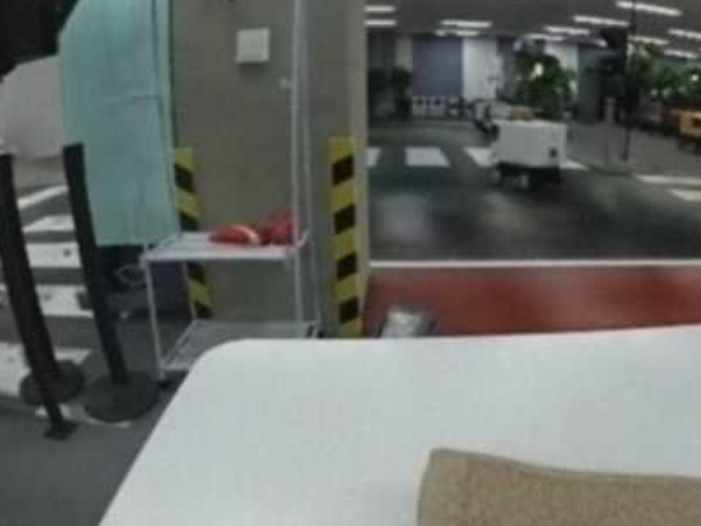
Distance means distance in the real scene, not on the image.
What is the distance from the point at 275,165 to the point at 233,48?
47.1 cm

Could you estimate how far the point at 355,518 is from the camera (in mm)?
231

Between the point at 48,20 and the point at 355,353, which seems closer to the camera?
the point at 355,353

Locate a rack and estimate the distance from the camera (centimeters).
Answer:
(180, 247), 175.9 centimeters

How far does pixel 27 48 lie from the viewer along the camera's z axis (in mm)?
1171

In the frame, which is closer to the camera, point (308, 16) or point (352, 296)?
point (308, 16)

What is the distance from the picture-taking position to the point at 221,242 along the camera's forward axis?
5.813 feet

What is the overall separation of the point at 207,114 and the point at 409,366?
1735 mm

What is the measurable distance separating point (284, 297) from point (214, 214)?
0.436m

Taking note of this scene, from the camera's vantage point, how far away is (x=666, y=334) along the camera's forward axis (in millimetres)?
371

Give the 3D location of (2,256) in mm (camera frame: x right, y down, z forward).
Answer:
(-1018, -19, 1280)

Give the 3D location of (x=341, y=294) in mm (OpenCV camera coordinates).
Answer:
(-35, 123, 2036)

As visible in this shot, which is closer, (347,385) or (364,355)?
(347,385)

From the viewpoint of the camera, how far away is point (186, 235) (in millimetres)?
1937

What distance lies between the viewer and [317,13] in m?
1.703

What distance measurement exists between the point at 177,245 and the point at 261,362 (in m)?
1.541

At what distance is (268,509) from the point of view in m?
0.239

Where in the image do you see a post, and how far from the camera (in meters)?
[100,404], 1.617 meters

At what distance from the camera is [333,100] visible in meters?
1.803
